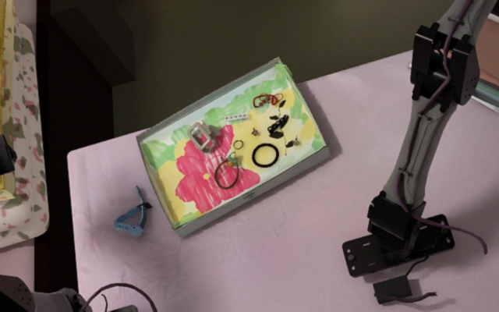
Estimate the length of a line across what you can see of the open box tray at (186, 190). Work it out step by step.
Physical size ≈ 37.4 cm
Edge pixels: (153, 188), (307, 104)
Apparent size = √((307 - 153)² + (188 - 104)²) = 175 px
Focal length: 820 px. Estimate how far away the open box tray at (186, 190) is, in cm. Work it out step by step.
Distance from the camera = focal length · physical size / apparent size = 820 · 37.4 / 175 = 175.2 cm
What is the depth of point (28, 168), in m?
2.069
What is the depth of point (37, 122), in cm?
221.6
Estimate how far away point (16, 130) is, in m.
2.095
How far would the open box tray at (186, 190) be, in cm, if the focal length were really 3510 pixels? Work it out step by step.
Distance from the camera = focal length · physical size / apparent size = 3510 · 37.4 / 175 = 750.1 cm
